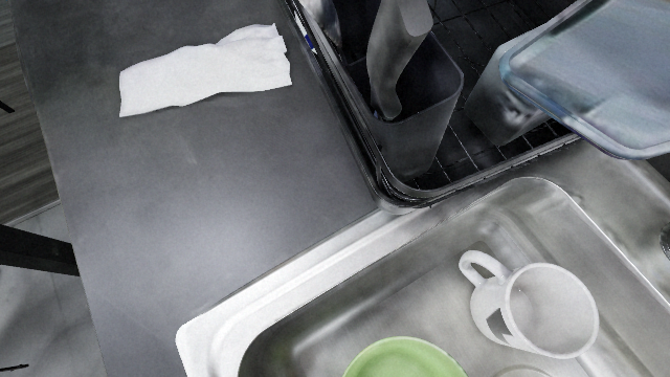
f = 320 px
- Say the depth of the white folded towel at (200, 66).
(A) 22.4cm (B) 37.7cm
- (B) 37.7cm
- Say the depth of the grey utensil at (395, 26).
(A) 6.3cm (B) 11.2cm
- (A) 6.3cm
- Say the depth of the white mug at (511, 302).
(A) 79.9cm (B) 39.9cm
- (B) 39.9cm
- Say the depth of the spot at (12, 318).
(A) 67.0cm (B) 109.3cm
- (B) 109.3cm
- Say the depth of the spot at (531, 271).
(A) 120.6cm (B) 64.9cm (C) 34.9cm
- (C) 34.9cm
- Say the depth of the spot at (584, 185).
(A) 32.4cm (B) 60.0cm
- (A) 32.4cm
